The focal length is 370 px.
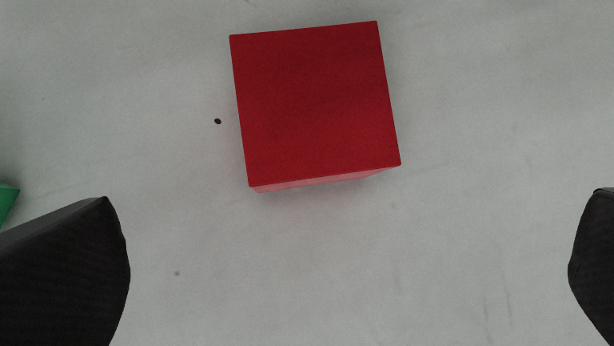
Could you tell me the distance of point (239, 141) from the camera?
16.8 cm

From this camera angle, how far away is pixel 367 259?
0.168m

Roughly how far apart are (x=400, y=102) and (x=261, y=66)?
8.1cm

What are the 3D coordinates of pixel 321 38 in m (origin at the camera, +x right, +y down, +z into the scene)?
(0.005, -0.044, 0.123)

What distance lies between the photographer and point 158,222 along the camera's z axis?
162 millimetres

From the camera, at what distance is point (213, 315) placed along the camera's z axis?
0.160m

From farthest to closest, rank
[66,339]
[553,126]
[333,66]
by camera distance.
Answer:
[553,126] > [333,66] > [66,339]

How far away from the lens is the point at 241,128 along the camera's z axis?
0.387 ft

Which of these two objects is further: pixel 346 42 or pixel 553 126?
pixel 553 126

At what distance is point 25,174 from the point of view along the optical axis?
159mm

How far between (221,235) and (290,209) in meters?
0.032

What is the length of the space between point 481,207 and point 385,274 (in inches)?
2.18

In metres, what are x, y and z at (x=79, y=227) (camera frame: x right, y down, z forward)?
(-0.037, 0.009, 0.061)

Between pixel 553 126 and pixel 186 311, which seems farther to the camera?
pixel 553 126

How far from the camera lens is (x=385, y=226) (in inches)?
6.69

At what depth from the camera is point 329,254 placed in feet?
0.547

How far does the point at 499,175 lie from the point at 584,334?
0.083 metres
